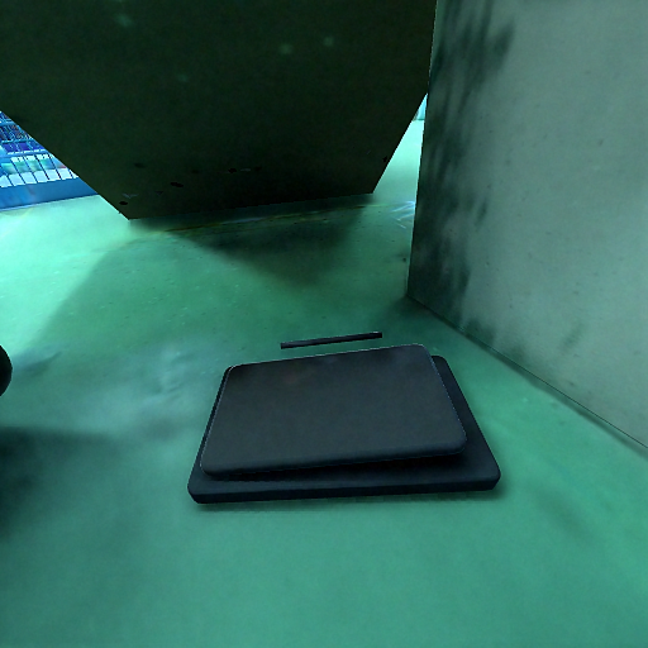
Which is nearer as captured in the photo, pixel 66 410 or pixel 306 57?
pixel 66 410

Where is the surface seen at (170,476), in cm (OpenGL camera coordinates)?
(-9.5, -9.5, -18.8)

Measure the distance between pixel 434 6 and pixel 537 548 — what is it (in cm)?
47.8

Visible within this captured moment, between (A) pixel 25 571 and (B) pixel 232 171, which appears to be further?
(B) pixel 232 171

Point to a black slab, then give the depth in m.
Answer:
(257, 424), 0.185 m

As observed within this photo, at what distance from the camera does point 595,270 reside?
0.581 feet

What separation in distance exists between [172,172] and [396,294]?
428mm

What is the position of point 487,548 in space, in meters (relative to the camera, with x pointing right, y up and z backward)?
(0.081, -0.112, -0.150)

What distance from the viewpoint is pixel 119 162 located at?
0.458 metres

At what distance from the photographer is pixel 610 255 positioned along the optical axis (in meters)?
0.169

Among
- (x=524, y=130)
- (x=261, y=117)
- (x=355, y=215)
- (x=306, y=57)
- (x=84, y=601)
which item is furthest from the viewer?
(x=355, y=215)

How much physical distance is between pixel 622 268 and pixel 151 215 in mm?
722

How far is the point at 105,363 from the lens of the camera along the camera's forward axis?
0.274 metres

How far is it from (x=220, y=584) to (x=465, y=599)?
11.3 centimetres

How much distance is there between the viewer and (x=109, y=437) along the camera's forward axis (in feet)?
0.697

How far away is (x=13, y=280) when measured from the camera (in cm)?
42.3

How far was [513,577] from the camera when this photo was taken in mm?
141

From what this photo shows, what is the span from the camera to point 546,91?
169 mm
